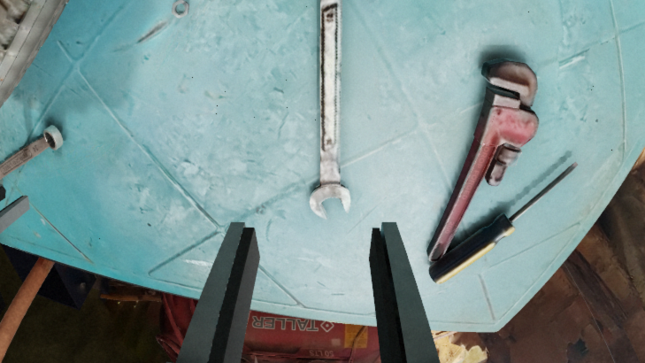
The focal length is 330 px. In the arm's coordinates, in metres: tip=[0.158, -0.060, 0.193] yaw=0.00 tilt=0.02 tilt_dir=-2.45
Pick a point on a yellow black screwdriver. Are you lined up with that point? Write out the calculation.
Yellow black screwdriver: at (474, 245)
Where the gripper would land: (324, 93)
Error right in the image ≈ 0.130 m
Error up in the image ≈ -0.124 m
Image right, in the arm's axes = (cos(yaw), sin(yaw)) = (cos(0.00), sin(0.00)) = (1.000, 0.000)
Image up, in the arm's axes = (-sin(yaw), cos(yaw)) = (0.000, 1.000)
Move = error right × image right + error up × image up = 0.130 × (1.000, 0.000) + (-0.124) × (0.000, 1.000) = (0.130, -0.124) m
Target = tip + move = (0.158, -0.060) + (0.130, -0.124) = (0.288, -0.184) m
Distance to move = √(0.130² + (-0.124)²) = 0.180 m
Lined up (within 0.02 m)? 0.180 ≥ 0.02, so no
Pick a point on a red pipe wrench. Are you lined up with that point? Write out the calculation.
Red pipe wrench: at (487, 154)
Where the gripper would land: (324, 93)
Error right in the image ≈ 0.117 m
Error up in the image ≈ -0.036 m
Image right, in the arm's axes = (cos(yaw), sin(yaw)) = (cos(0.00), sin(0.00)) = (1.000, 0.000)
Image up, in the arm's axes = (-sin(yaw), cos(yaw)) = (0.000, 1.000)
Move = error right × image right + error up × image up = 0.117 × (1.000, 0.000) + (-0.036) × (0.000, 1.000) = (0.117, -0.036) m
Target = tip + move = (0.158, -0.060) + (0.117, -0.036) = (0.275, -0.096) m
Distance to move = √(0.117² + (-0.036)²) = 0.122 m
Lined up (within 0.02 m)? 0.122 ≥ 0.02, so no
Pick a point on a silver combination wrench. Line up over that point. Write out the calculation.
Silver combination wrench: at (331, 3)
Where the gripper would land: (324, 93)
Error right in the image ≈ 0.004 m
Error up in the image ≈ 0.058 m
Image right, in the arm's axes = (cos(yaw), sin(yaw)) = (cos(0.00), sin(0.00)) = (1.000, 0.000)
Image up, in the arm's axes = (-sin(yaw), cos(yaw)) = (0.000, 1.000)
Move = error right × image right + error up × image up = 0.004 × (1.000, 0.000) + 0.058 × (0.000, 1.000) = (0.004, 0.058) m
Target = tip + move = (0.158, -0.060) + (0.004, 0.058) = (0.162, -0.002) m
Distance to move = √(0.004² + 0.058²) = 0.058 m
Already lined up (within 0.02 m)? 0.058 ≥ 0.02, so no
